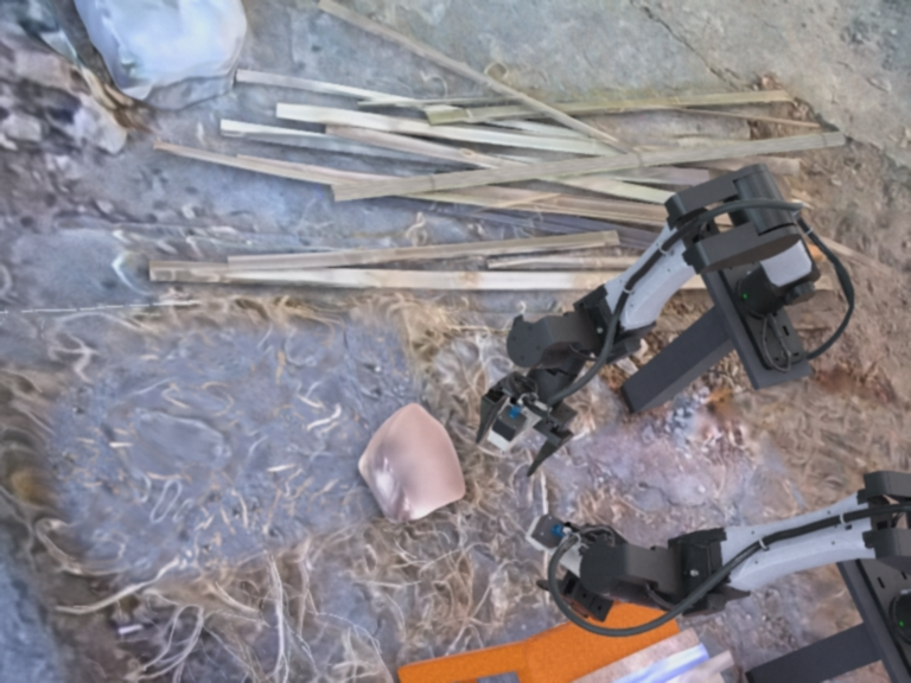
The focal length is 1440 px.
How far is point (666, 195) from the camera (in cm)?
235.2
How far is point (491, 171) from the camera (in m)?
2.245
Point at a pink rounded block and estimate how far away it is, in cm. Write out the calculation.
Location: (425, 461)
Opposite edges: (387, 419), (432, 510)
Size in pixels = sqrt((432 - 387)**2 + (510 - 419)**2) = 102 px
Physical size ~ 14.6 cm
Distance from the camera = focal length * physical size / size in pixels = 1440 * 14.6 / 102 = 206.1 cm
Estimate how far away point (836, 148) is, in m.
2.591
